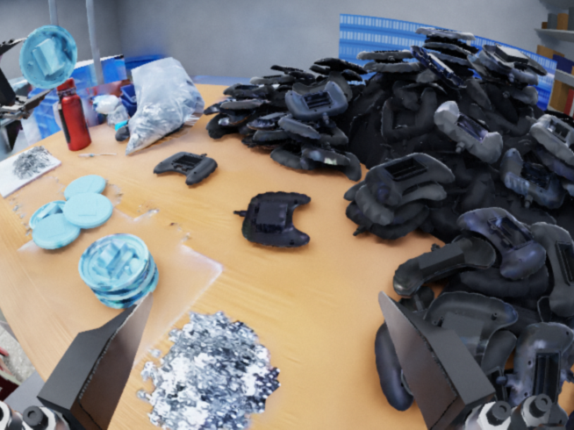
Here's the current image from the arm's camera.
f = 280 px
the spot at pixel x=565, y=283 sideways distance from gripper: Right: 32.7 cm
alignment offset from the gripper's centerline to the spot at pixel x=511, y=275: Right: 24.9 cm; down: 7.6 cm
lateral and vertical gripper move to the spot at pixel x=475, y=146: Right: 29.0 cm; up: 3.0 cm
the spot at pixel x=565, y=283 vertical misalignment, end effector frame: Down: 8.3 cm
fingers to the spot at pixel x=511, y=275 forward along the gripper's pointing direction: 7.5 cm
